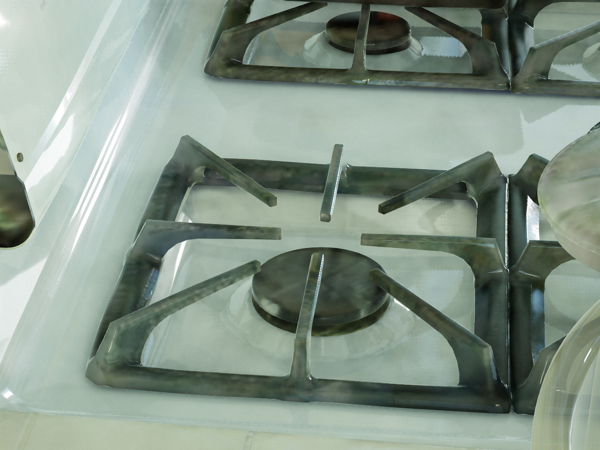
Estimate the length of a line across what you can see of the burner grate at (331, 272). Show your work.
Real span ≈ 22.7 cm
Edge pixels: (123, 260), (509, 283)
Apparent span = √((509 - 123)² + (283 - 260)²) = 387 px
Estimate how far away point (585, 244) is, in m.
0.790
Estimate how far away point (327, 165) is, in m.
1.100
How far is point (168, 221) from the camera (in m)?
0.988
